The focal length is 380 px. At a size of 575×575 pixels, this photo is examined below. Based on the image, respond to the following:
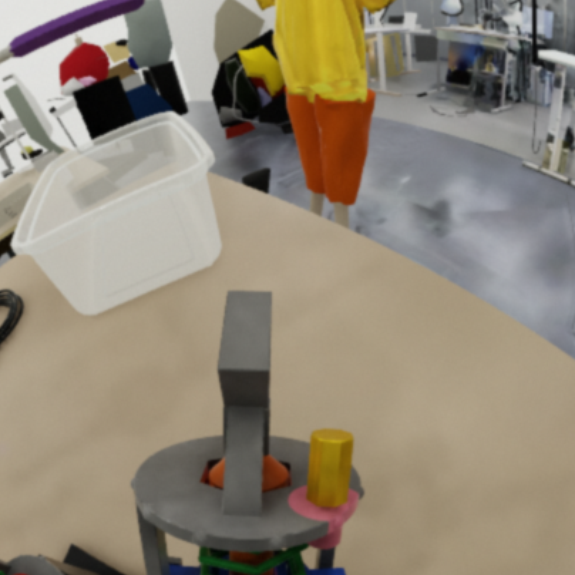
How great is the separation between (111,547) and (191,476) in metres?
0.18

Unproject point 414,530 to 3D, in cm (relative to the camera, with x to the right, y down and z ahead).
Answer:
(7.8, 13.9, 18.2)

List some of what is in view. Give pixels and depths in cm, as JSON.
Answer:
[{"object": "clear plastic storage bin", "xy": [115, 187], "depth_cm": 56.5}, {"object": "rod", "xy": [125, 6], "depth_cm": 15.2}]

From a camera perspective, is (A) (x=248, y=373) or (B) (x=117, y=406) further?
(B) (x=117, y=406)

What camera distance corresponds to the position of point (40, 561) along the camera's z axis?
4.94 inches

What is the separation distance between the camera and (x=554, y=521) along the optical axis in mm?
164

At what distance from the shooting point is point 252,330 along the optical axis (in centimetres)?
8.8

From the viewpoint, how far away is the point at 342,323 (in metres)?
0.31

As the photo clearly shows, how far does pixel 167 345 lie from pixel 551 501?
0.33 metres

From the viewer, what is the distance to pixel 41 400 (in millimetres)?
296

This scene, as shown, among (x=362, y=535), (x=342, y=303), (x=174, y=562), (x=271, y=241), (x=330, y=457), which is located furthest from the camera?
(x=271, y=241)

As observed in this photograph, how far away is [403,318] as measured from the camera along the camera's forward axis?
1.014ft

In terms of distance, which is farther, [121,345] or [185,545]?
[121,345]

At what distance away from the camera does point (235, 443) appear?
0.09 meters

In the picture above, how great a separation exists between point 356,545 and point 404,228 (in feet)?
6.27

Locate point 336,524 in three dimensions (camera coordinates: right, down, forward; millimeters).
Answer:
(12, 53, 73)

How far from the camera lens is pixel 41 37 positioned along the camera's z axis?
0.14 m

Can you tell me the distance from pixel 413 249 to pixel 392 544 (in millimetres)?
1743
